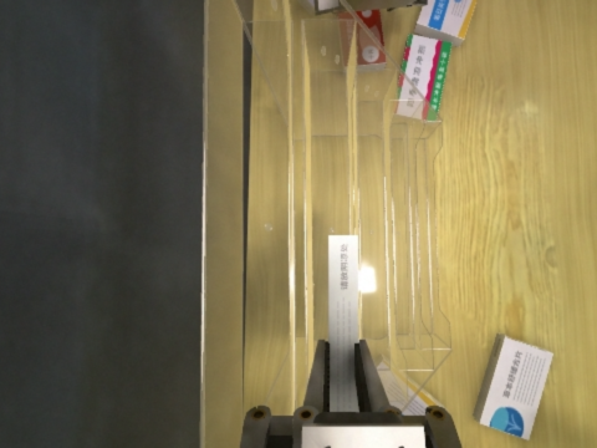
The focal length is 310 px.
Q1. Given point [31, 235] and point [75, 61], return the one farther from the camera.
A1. Point [75, 61].

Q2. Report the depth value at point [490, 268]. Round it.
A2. 45 centimetres.

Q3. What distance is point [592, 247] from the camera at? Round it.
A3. 43 centimetres.

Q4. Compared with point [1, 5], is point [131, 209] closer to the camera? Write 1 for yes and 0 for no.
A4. 0

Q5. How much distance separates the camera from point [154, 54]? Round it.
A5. 26 centimetres.

